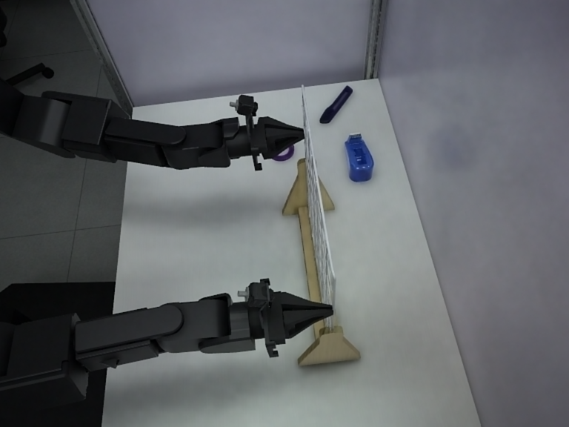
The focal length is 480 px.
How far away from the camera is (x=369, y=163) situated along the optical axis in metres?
1.13

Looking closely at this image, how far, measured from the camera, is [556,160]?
54.1cm

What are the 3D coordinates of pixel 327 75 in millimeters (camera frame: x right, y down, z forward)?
(122, -394, 1372)

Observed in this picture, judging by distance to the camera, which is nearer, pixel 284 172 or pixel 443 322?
pixel 443 322

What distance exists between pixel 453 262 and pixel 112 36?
3.162 feet

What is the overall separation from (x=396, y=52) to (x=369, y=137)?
0.712 ft

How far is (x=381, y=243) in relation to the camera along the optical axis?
3.526 ft

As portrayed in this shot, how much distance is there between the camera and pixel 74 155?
3.059 ft

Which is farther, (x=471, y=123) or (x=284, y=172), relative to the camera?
(x=284, y=172)

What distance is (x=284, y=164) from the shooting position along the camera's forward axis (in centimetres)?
121.0

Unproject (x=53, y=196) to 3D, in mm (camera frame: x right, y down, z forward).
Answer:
(-1046, -76, 2154)

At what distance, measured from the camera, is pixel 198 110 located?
4.367ft

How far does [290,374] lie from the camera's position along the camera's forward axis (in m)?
0.93

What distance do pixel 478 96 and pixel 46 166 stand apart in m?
2.09

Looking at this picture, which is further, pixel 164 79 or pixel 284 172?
pixel 164 79

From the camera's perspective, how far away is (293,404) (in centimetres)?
90.5

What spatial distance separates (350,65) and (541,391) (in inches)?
38.47
